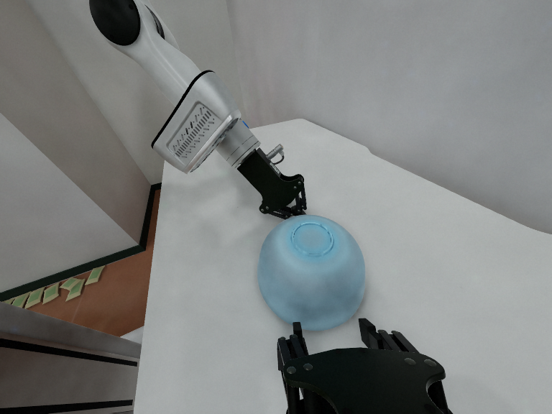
farther from viewpoint the blue bowl near (310, 273) vs pixel (343, 394) = the blue bowl near (310, 273)
pixel (354, 214) distance from the blue bowl near (310, 273) = 19.5 centimetres
foreground pick, pixel (534, 137) vs pixel (212, 395) = pixel (212, 395)
closest to lens, pixel (242, 351) or pixel (354, 214) = pixel (242, 351)
